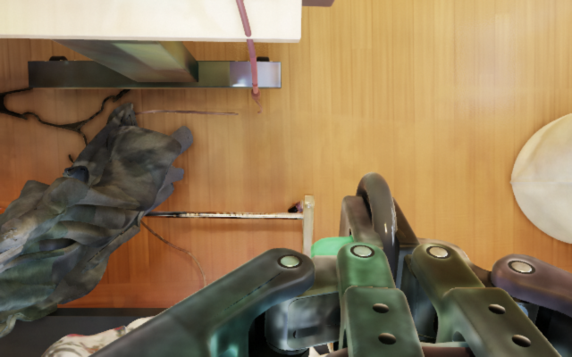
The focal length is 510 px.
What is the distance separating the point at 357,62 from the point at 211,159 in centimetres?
48.1

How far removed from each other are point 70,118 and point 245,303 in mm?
1405

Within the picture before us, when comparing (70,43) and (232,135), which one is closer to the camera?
(70,43)

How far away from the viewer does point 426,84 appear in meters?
1.42

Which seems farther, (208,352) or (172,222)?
(172,222)

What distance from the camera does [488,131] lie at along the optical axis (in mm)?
1435

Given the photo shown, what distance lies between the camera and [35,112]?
1369mm

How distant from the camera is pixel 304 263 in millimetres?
118

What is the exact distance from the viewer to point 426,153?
4.694 feet

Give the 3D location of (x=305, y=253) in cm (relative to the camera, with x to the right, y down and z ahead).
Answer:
(4.9, 19.1, 131.3)

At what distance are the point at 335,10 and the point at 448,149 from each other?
49.4 cm

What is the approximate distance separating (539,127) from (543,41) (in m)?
0.24

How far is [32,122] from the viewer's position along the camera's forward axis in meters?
1.37

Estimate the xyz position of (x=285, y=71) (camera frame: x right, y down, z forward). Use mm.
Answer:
(-1, -290, 1395)

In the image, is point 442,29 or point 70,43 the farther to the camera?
point 442,29

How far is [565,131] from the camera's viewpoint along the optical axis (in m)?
1.22

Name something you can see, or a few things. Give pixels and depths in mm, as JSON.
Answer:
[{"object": "clothes rack", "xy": [307, 199], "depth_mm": 1302}, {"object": "black clothes hanger", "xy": [374, 189], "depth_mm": 148}, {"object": "dark grey garment", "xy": [82, 211], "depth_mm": 828}]

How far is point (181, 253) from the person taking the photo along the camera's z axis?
1416 mm
